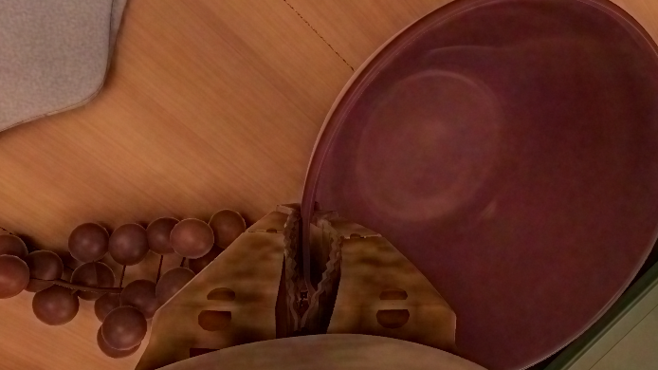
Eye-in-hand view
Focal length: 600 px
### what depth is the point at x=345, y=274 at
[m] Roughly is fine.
About 0.15 metres

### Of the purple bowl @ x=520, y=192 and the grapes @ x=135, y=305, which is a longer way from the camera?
The purple bowl

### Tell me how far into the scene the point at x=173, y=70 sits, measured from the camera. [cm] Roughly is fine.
About 25 centimetres

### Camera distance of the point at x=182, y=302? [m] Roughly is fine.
About 0.14 metres

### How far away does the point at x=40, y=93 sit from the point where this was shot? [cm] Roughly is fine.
About 23 centimetres

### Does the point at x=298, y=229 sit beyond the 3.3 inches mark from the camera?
Yep

